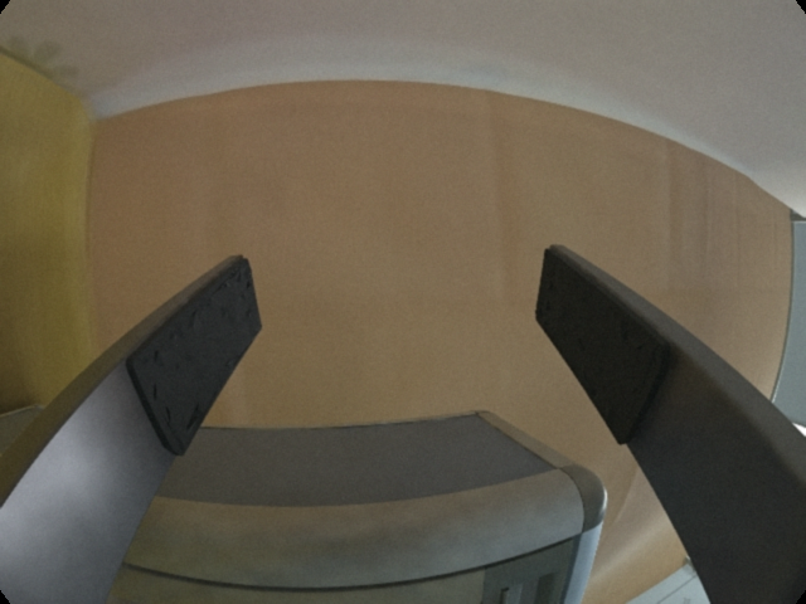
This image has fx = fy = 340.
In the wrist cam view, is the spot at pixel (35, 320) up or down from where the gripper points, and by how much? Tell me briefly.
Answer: 2.9 cm down in the wrist view.
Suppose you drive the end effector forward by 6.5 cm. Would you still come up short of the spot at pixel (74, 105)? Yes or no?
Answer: yes
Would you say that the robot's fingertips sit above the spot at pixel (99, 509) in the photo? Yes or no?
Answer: Yes.
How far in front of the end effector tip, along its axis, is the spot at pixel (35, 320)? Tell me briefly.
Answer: 2.9 cm in the pointing direction.
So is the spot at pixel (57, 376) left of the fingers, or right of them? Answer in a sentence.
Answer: For the spot at pixel (57, 376), it's left.
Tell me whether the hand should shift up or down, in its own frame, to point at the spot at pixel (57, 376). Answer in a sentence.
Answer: Go down.
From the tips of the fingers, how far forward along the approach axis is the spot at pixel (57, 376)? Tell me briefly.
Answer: Something like 2.8 cm.
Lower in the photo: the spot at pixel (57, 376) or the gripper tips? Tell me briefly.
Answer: In the photo, the spot at pixel (57, 376) appears lower than the gripper tips.
